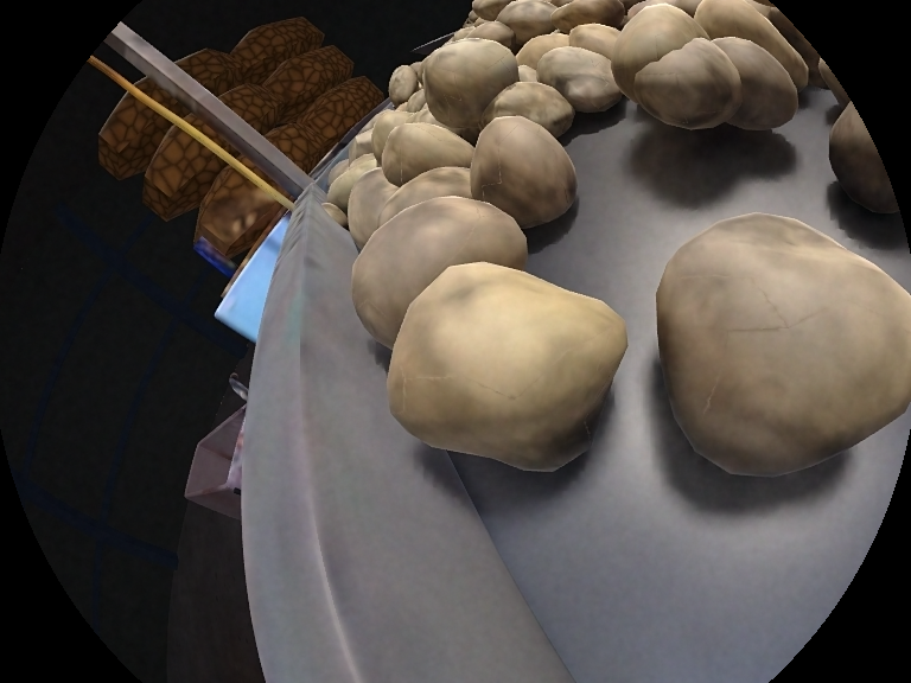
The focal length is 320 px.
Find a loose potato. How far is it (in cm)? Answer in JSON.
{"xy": [537, 396], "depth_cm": 4.0}
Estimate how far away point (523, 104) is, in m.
0.114
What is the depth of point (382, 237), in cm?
7.3
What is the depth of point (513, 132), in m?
0.083
